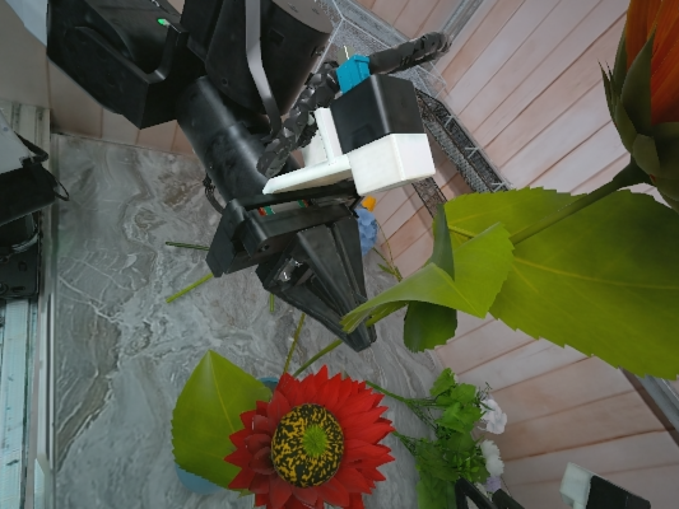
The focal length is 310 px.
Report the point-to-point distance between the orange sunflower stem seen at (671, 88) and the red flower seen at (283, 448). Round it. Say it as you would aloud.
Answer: twenty-one centimetres
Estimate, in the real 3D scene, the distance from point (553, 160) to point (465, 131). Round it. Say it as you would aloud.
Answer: twenty centimetres
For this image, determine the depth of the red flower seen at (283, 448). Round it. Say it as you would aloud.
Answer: eighteen centimetres
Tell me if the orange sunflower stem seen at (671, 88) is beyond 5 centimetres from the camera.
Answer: yes
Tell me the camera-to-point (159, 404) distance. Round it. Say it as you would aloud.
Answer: forty-five centimetres
